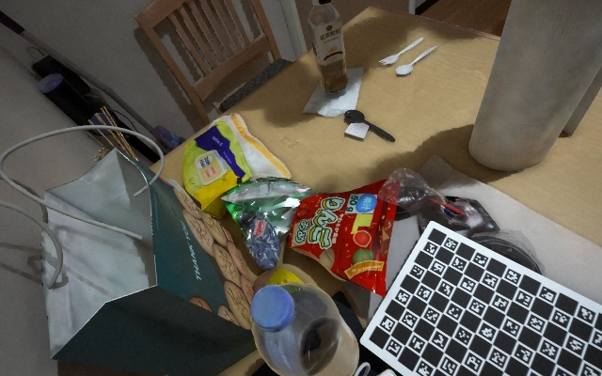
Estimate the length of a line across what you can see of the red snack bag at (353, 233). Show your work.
Actual span ≈ 15.8 cm
Edges: (290, 226), (390, 238)
Apparent span = √((390 - 290)² + (238 - 226)²) = 101 px
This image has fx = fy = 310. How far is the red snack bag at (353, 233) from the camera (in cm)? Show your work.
Distance = focal length · actual span / apparent span = 310 · 15.8 / 101 = 48.5 cm
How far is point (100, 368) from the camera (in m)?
0.317
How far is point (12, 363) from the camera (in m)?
0.242
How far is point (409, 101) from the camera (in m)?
0.673
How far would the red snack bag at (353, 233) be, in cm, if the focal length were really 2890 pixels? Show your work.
Distance = focal length · actual span / apparent span = 2890 · 15.8 / 101 = 452.1 cm
